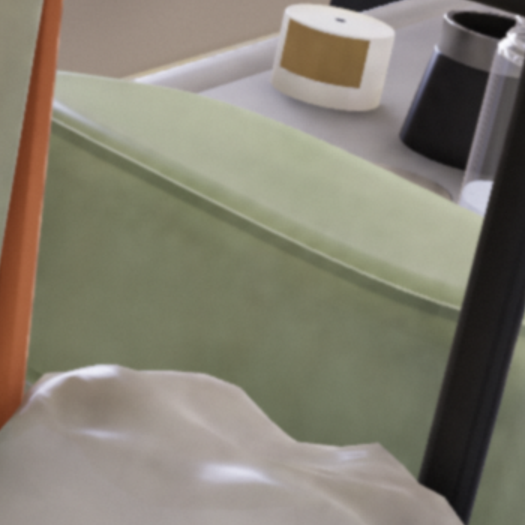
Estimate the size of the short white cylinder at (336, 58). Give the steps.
True size ≈ 4.7 cm
Edges: (277, 45), (386, 69)
Size in pixels = √((386 - 277)² + (69 - 45)²) = 112 px
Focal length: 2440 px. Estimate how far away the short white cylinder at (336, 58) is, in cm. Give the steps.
Depth = focal length × true size / size in pixels = 2440 × 4.7 / 112 = 102.4 cm
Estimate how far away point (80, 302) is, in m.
0.423
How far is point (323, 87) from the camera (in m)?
1.026
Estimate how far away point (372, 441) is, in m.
0.408
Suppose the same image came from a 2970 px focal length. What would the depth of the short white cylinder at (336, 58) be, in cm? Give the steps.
Depth = focal length × true size / size in pixels = 2970 × 4.7 / 112 = 124.6 cm
